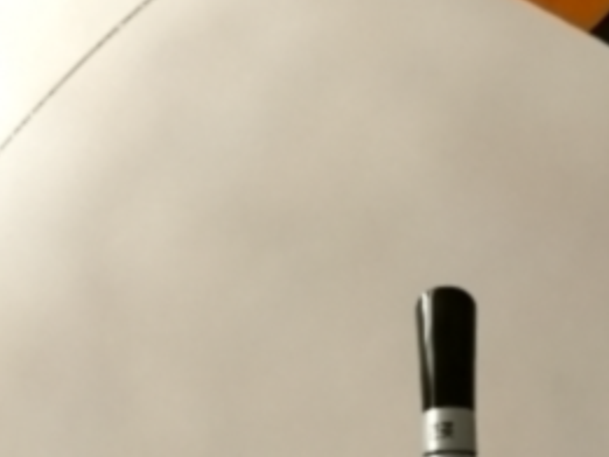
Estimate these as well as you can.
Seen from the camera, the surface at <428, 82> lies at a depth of 41.0 centimeters.
